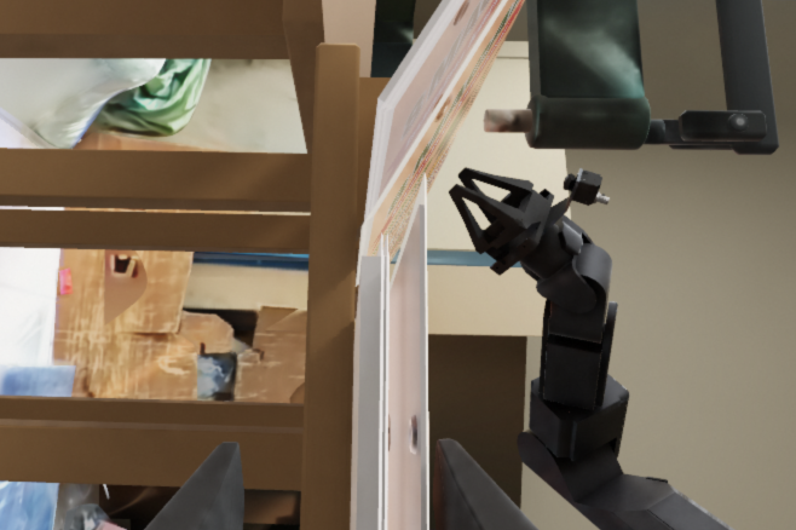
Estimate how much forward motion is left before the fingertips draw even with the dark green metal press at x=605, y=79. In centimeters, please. 37.5 centimeters
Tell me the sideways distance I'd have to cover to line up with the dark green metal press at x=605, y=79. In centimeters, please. 19.6 centimeters to the right
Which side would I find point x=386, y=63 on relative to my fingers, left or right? Right
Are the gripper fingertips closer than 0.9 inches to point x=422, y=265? No
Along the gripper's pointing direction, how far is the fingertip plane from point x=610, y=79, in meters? 0.375 meters
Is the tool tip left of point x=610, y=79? Yes
